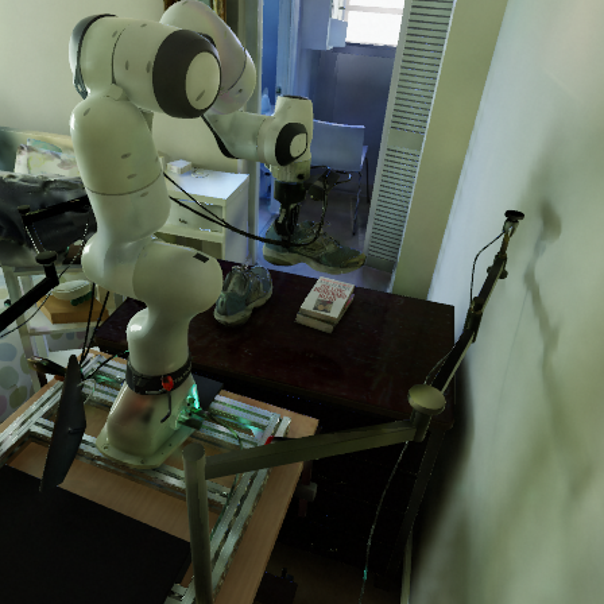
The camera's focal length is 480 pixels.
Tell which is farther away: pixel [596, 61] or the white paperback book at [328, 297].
The white paperback book at [328, 297]
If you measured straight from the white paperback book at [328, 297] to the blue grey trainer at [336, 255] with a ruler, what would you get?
0.19 m
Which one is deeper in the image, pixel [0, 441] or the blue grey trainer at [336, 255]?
The blue grey trainer at [336, 255]
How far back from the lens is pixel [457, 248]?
1.90 m
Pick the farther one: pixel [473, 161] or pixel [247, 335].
Pixel [473, 161]
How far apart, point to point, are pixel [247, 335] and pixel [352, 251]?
0.35 m
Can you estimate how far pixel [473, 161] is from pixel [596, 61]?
1.20 m
